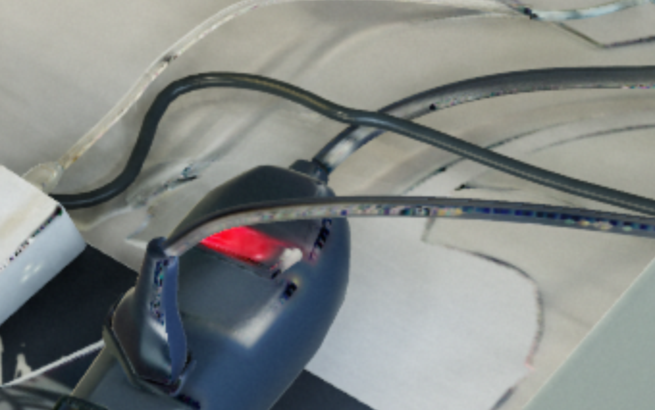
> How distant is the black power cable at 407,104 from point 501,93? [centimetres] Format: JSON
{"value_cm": 3}
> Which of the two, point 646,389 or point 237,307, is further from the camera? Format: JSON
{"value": "point 237,307"}
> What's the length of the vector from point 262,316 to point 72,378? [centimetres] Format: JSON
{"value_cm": 7}
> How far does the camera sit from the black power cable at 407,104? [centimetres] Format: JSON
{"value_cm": 153}
